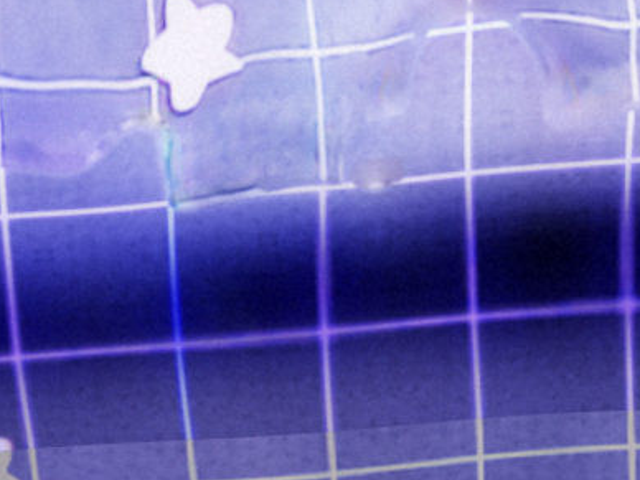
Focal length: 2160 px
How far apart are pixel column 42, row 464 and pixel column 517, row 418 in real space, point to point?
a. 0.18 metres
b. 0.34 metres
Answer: b.
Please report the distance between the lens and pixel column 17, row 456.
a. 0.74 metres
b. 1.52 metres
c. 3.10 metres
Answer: b.
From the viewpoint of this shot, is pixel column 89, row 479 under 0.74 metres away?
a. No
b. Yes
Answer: a.
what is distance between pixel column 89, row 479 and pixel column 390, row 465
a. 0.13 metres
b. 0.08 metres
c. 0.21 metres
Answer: c.
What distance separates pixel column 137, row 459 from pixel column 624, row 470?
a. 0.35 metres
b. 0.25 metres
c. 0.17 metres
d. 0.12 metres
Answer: a.
